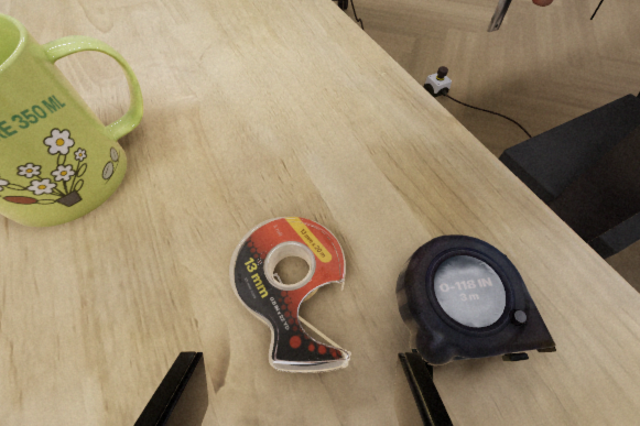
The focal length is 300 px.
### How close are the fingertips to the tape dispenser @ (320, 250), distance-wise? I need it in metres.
0.079

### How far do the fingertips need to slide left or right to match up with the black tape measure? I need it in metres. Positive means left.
-0.074

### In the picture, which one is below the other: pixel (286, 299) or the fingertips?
the fingertips

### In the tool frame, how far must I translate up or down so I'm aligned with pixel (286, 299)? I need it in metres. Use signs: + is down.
0.011

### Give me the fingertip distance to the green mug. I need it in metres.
0.178

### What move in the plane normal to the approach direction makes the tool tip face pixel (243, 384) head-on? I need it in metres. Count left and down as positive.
(0.033, 0.049)

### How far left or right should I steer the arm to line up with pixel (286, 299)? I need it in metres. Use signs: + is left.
0.012

